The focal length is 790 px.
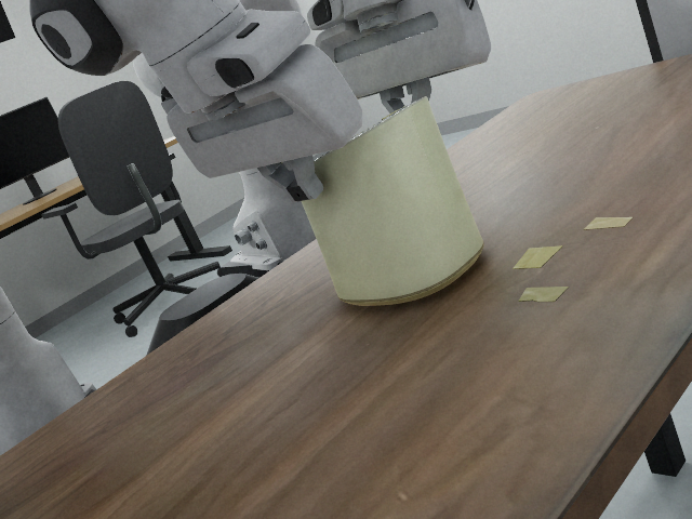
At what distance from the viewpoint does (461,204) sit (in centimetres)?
72.0

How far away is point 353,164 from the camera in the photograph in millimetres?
673

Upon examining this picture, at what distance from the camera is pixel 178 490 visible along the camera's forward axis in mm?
564

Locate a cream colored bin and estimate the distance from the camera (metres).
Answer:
[385,181], 0.672 metres

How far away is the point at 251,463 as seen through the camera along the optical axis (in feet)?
1.830

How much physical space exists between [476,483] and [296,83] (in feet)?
1.003

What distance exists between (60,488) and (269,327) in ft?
0.829

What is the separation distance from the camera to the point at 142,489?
589 millimetres

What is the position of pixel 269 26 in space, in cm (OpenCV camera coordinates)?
(-5.6, -17.2, 58.0)

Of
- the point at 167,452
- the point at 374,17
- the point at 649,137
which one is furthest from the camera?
the point at 649,137

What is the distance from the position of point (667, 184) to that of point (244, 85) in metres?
0.404

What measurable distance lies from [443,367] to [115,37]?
355 mm

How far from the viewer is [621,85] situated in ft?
3.809

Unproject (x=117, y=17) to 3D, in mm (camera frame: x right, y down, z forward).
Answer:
(-172, -182, 591)

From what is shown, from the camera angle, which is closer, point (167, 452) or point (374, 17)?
point (167, 452)

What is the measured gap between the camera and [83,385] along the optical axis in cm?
100.3

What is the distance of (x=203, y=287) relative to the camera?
1146mm

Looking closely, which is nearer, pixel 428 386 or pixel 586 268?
pixel 428 386
